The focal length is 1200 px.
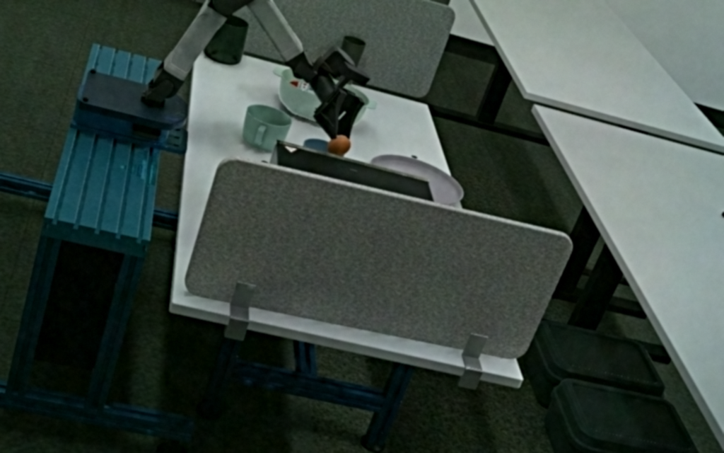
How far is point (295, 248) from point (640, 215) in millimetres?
1184

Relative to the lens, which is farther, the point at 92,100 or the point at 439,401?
the point at 439,401

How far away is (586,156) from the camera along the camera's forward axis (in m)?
3.474

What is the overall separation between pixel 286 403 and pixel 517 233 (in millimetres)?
1035

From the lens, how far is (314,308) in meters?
2.484

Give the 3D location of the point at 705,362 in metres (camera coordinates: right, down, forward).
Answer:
(0.734, 0.290, 2.562)

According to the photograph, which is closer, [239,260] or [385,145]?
[239,260]

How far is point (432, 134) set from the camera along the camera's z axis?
12.044 ft

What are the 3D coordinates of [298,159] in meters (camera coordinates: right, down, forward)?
(-0.141, -0.149, 2.668)

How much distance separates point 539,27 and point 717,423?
2.539m

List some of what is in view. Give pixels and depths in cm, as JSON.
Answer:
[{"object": "green cup", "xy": [264, 137], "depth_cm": 313.7}]

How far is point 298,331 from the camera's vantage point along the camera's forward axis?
2.448 metres

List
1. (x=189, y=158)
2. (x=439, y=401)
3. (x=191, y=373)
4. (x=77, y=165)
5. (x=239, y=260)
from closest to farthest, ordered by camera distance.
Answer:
(x=239, y=260) → (x=77, y=165) → (x=189, y=158) → (x=191, y=373) → (x=439, y=401)

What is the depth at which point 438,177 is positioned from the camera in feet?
11.072

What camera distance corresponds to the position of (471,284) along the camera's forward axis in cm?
250.4

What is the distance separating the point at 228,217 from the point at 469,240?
0.493 m

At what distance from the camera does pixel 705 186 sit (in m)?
3.578

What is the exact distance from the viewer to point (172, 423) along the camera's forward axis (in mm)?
2818
